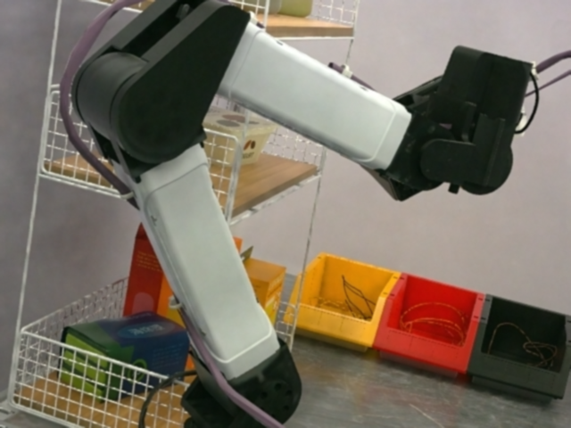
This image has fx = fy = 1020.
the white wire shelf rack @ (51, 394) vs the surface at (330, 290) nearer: white wire shelf rack @ (51, 394)
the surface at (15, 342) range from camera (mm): 986
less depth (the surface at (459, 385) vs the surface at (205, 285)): surface at (205, 285)
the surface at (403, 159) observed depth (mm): 822
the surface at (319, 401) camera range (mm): 1158
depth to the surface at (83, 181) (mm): 934
